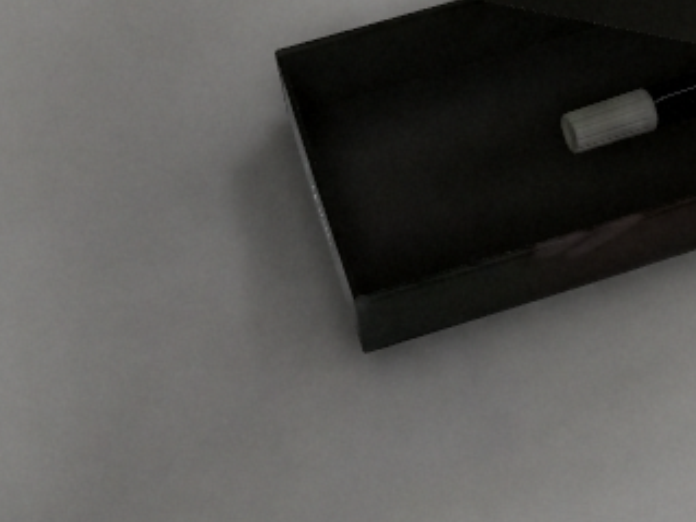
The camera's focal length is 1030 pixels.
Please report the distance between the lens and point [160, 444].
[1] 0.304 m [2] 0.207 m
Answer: [1] 0.304 m
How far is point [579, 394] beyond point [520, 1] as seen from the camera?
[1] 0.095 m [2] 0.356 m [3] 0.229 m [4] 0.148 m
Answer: [1] 0.095 m
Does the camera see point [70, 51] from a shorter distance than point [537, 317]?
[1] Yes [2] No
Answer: [2] No
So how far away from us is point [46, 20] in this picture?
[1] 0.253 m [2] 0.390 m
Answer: [2] 0.390 m
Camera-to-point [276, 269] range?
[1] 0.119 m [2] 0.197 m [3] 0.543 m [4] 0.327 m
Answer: [4] 0.327 m
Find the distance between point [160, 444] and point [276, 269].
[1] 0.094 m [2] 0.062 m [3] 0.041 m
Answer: [2] 0.062 m
